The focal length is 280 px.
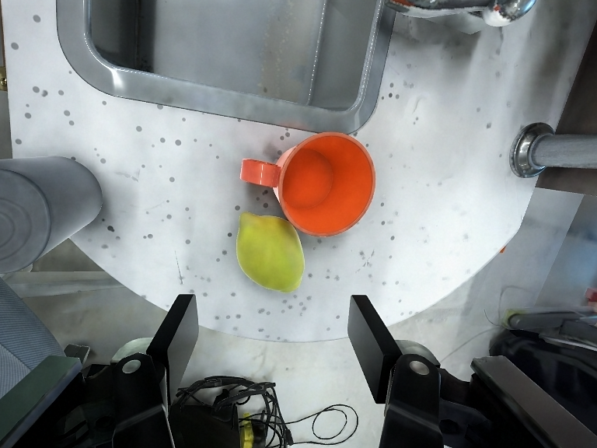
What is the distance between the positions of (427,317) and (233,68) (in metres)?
1.135

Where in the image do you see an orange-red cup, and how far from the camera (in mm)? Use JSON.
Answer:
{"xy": [337, 170], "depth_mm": 188}

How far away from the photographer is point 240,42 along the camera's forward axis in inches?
8.45

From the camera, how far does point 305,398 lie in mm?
1011

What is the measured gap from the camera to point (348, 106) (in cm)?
19.4

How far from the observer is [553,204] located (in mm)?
1155

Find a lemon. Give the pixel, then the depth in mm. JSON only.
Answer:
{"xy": [271, 250], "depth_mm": 158}

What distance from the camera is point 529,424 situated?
6.8cm

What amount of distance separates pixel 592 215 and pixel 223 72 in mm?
1603

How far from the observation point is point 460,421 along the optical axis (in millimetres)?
82

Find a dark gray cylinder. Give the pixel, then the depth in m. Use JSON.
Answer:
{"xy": [58, 194], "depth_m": 0.105}

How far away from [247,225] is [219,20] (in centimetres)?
16.5

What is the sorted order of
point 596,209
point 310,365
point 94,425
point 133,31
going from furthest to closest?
1. point 596,209
2. point 310,365
3. point 133,31
4. point 94,425

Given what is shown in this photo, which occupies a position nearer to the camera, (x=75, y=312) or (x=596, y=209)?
(x=75, y=312)

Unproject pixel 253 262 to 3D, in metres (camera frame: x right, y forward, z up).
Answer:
(-0.029, 0.161, -0.023)

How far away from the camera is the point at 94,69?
0.442 ft

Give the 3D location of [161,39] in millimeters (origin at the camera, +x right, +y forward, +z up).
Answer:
(-105, 195, 138)

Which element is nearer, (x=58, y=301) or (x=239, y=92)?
(x=239, y=92)

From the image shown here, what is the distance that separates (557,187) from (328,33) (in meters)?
0.227

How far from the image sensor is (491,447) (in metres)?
0.079
